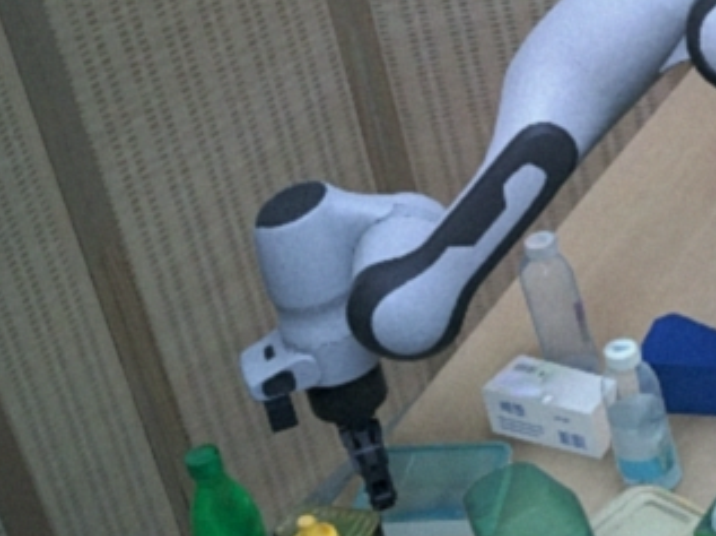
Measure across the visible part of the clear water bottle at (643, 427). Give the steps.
Physical size: about 5.6 cm
Edges: (610, 436), (668, 421)
Size in pixels = sqrt((668 - 610)^2 + (436 - 421)^2) = 60 px
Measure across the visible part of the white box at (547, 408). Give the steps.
Physical size: about 8.1 cm
Edges: (539, 442), (559, 364)
Size in pixels = sqrt((559 - 539)^2 + (442 - 364)^2) = 81 px
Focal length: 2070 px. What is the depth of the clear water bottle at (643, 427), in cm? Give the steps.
Distance = focal length * physical size / size in pixels = 2070 * 5.6 / 60 = 193.2 cm
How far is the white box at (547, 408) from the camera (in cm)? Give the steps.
Distance = focal length * physical size / size in pixels = 2070 * 8.1 / 81 = 207.0 cm
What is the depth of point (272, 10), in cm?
299.7
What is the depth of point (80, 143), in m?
2.812
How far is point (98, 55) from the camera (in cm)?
280.5
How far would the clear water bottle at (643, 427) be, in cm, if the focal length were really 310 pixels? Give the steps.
Distance = focal length * physical size / size in pixels = 310 * 5.6 / 60 = 28.9 cm
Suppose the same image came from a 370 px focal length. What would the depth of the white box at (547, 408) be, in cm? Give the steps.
Distance = focal length * physical size / size in pixels = 370 * 8.1 / 81 = 37.0 cm
